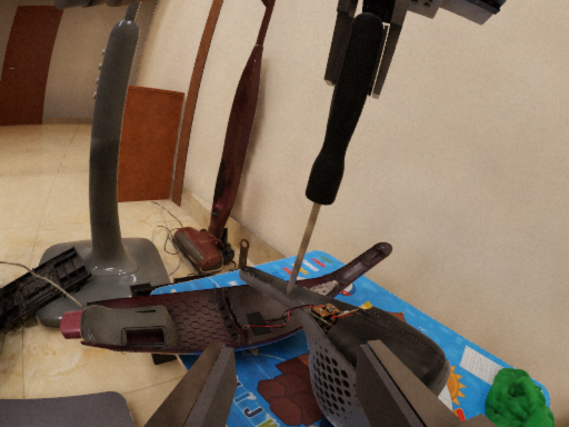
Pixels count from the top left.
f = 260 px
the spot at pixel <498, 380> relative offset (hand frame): right by 32.4 cm; down by 20.5 cm; forward by 17.9 cm
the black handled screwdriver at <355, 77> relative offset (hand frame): right by 3.3 cm; up by 11.7 cm; forward by 4.9 cm
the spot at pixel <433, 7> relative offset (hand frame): right by 8.7 cm; up by 17.1 cm; forward by 3.1 cm
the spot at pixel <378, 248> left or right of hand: right
